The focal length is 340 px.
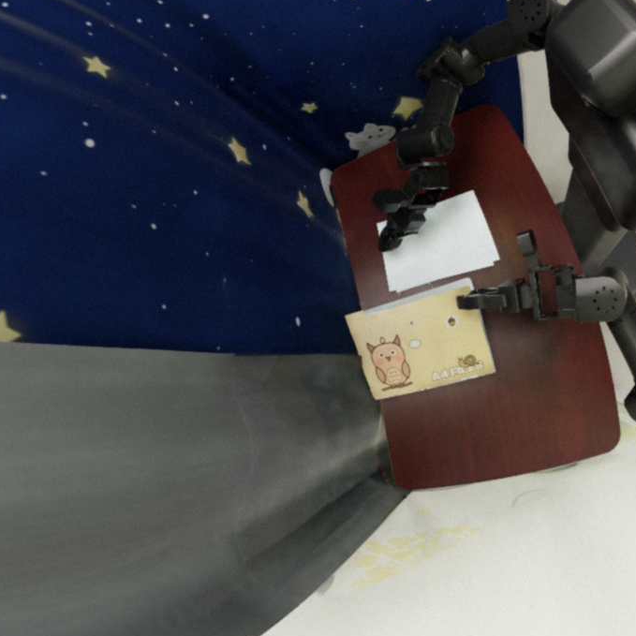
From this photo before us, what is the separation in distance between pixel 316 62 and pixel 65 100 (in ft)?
1.775

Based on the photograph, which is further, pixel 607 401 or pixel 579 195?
pixel 579 195

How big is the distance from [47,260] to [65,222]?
0.166 ft

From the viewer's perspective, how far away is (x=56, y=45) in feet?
0.909

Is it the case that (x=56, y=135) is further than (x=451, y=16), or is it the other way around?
(x=451, y=16)

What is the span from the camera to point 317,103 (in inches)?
29.27

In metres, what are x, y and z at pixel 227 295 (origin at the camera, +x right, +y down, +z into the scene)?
(-0.136, -0.033, 0.500)

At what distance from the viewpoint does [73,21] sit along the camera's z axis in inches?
11.72

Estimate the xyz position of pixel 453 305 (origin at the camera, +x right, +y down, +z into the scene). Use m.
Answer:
(0.309, -0.026, 0.736)

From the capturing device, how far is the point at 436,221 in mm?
857

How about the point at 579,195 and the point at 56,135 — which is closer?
the point at 56,135

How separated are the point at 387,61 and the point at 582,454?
3.411ft

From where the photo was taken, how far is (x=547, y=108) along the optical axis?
1298 millimetres

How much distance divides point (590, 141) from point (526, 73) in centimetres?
165.0

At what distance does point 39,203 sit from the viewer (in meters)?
0.265

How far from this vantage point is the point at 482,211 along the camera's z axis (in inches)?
31.29

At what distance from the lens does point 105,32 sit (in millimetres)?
353

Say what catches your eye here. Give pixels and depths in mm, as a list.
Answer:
- tan folder (455, 339): 752 mm
